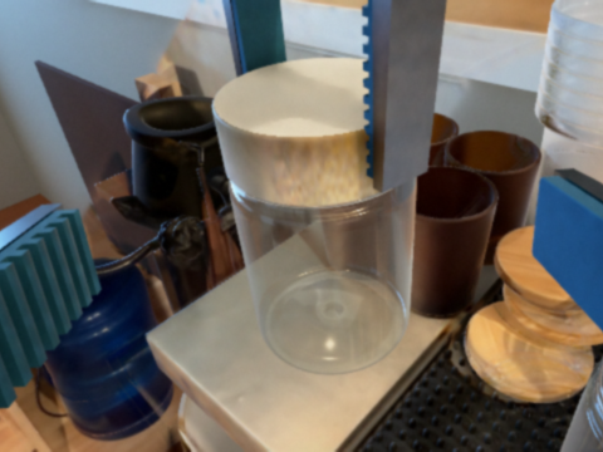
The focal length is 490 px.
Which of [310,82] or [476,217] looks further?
[476,217]

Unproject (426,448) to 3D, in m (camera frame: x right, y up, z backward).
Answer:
(0.069, -0.123, -0.265)

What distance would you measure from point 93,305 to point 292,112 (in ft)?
3.331

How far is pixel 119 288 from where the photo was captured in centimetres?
107.7

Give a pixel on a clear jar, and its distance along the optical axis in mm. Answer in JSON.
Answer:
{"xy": [356, 284], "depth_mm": 151}

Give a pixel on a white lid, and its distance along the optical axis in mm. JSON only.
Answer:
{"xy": [280, 133], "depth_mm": 124}

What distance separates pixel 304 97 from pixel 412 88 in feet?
0.125

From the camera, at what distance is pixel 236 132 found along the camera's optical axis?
0.424ft

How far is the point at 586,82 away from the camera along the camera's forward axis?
0.948 feet

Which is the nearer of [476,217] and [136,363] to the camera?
[476,217]

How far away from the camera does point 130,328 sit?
108.9 cm

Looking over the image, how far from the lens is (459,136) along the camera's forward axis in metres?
0.382

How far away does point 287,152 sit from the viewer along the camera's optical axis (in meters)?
0.124

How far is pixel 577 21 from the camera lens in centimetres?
28.1

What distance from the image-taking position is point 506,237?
0.311 meters

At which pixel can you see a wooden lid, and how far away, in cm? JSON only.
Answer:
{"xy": [485, 343], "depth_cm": 28.8}

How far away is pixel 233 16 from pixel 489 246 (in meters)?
0.285

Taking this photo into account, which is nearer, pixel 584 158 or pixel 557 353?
pixel 557 353

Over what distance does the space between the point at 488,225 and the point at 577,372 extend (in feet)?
0.324

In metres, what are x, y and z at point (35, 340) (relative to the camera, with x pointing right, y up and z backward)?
(-0.038, -0.016, -0.073)
